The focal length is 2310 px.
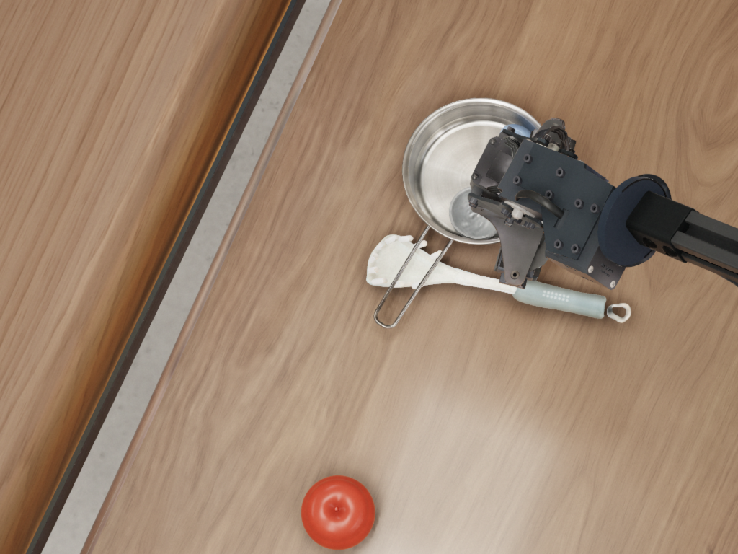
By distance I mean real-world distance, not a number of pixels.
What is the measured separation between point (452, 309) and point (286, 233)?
0.388 ft

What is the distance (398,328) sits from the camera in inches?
57.79

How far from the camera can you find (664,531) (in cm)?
142.9

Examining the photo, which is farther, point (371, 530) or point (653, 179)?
point (371, 530)

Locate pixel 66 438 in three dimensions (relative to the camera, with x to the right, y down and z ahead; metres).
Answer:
(-0.179, 0.096, 1.363)

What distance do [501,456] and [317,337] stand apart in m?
0.139

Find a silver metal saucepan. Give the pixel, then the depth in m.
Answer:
[429, 148], 1.493 m

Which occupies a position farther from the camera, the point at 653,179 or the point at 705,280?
the point at 705,280

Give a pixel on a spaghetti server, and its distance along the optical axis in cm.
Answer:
[593, 303], 145.4 cm

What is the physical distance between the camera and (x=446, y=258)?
1477mm

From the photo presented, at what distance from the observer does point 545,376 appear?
1456 mm

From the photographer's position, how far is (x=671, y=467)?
1.438 meters

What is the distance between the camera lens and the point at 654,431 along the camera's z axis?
144.4cm

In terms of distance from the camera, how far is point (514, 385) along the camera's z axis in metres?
1.456

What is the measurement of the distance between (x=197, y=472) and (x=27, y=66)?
0.275m

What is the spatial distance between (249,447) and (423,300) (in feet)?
0.474

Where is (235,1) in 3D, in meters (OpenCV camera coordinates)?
(-0.082, -0.170, 1.424)

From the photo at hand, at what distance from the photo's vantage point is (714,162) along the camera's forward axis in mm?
1484
